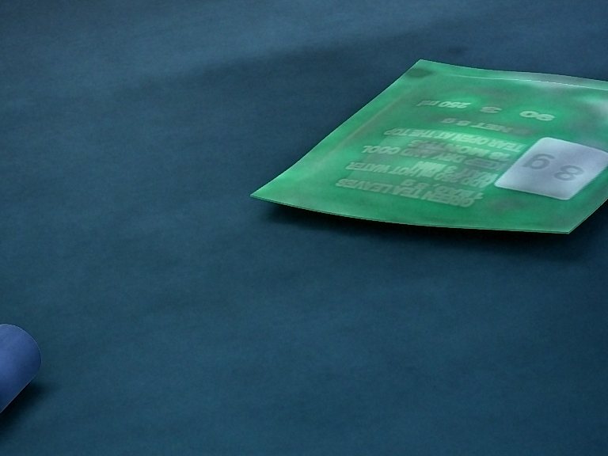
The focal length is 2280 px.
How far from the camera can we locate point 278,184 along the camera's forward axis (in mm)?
576

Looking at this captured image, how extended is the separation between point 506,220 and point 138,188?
10.9cm

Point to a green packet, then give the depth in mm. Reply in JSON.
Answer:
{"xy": [503, 155], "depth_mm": 570}

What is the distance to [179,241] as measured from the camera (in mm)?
567

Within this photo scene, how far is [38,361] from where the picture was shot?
503 mm

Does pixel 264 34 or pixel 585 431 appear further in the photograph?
pixel 264 34

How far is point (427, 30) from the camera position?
680 millimetres

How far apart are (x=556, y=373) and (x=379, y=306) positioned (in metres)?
0.05

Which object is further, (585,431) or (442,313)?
(442,313)

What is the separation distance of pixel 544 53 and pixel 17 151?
0.501 feet

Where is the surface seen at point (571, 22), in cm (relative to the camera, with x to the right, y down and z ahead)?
(7.9, -6.1, 67.2)

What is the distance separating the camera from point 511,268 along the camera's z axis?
1.748ft

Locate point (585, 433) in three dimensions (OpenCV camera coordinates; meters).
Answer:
(0.057, 0.042, 0.463)

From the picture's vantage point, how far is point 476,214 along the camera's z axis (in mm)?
546

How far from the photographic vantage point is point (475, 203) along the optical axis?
550mm

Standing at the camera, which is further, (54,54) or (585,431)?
(54,54)

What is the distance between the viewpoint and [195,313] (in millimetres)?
531

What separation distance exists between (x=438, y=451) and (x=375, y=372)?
37 millimetres
